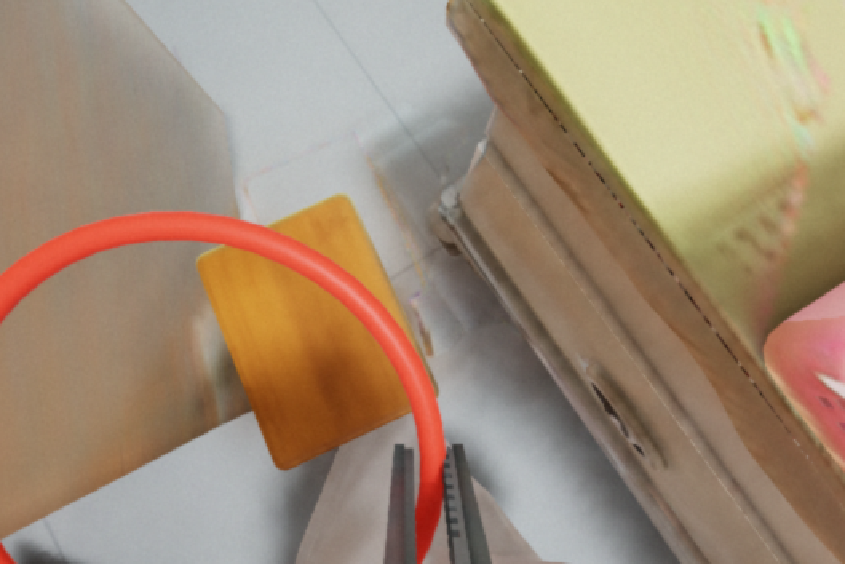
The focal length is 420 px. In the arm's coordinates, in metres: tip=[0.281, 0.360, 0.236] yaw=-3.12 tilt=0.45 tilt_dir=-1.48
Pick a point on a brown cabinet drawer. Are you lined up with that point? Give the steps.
Brown cabinet drawer: at (644, 432)
Going straight down, the gripper lands at: (422, 370)
Gap right in the picture ≈ 0.206 m
Gap up in the picture ≈ -0.055 m
Picture right, in the arm's axes = (cos(yaw), sin(yaw)) = (cos(-3.12), sin(-3.12)) = (-1.000, -0.022)
Picture up, in the arm's axes = (-sin(yaw), cos(yaw)) = (0.022, -1.000)
Move = gap right * picture right + gap up * picture up = 0.206 * (-1.000, -0.022) + (-0.055) * (0.022, -1.000) = (-0.207, 0.050) m
Target = tip + move = (0.281, 0.360) + (-0.207, 0.050) = (0.074, 0.410) m
Distance to move = sqrt((-0.207)^2 + 0.050^2) = 0.213 m
Lined up (within 0.02 m)? 0.213 >= 0.02, so no
